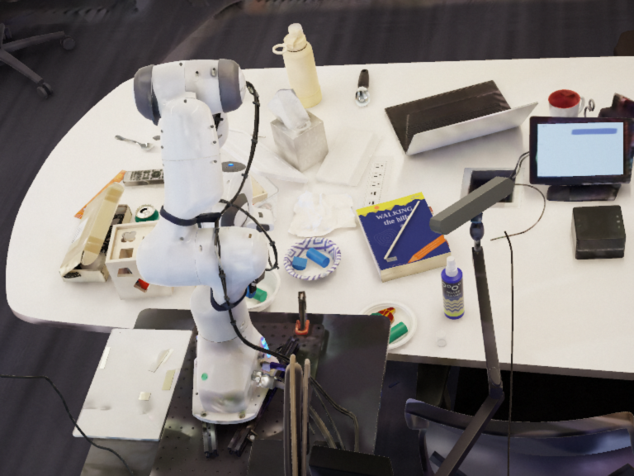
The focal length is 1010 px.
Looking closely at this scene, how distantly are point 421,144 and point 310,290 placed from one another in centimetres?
53.5

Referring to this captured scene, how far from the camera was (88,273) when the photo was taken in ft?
8.803

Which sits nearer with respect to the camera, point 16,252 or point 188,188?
point 188,188

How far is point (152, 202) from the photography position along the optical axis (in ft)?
9.530

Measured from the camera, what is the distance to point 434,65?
124.87 inches

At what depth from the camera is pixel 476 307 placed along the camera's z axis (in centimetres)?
244.8

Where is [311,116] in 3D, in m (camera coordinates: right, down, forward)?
(-0.015, -0.346, 2.870)

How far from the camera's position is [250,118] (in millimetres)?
3119

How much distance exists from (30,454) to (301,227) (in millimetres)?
1267

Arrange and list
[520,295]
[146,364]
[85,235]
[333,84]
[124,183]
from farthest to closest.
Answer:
[333,84] → [124,183] → [85,235] → [520,295] → [146,364]

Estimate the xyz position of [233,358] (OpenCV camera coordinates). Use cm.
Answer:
(-17.0, 24.4, 205.0)

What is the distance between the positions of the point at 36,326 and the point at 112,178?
0.924m

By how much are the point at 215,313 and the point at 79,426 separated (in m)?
0.452

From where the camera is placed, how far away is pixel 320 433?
2.085 m

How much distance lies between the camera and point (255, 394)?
2.095 m

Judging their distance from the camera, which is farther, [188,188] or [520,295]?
[520,295]

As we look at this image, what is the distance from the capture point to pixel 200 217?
1.911 m
